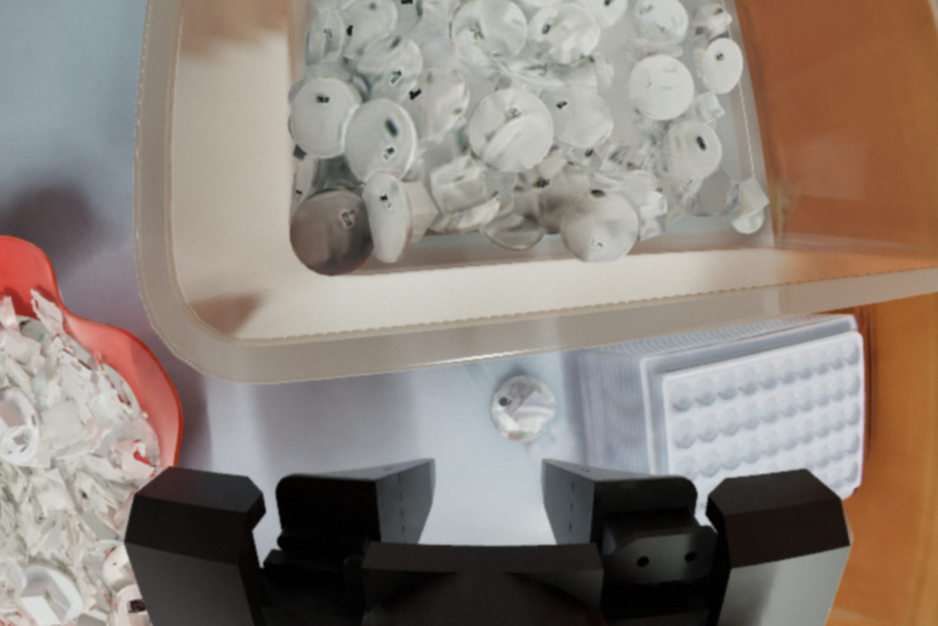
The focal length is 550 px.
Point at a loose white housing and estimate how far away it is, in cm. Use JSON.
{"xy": [531, 394], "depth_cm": 24.8}
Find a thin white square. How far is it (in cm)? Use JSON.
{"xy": [72, 428], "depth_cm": 17.3}
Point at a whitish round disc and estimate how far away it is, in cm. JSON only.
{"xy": [490, 24], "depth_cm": 21.6}
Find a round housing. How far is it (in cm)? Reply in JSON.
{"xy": [50, 589], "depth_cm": 15.3}
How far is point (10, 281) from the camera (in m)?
0.169
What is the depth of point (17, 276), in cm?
16.8
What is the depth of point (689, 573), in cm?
11.5
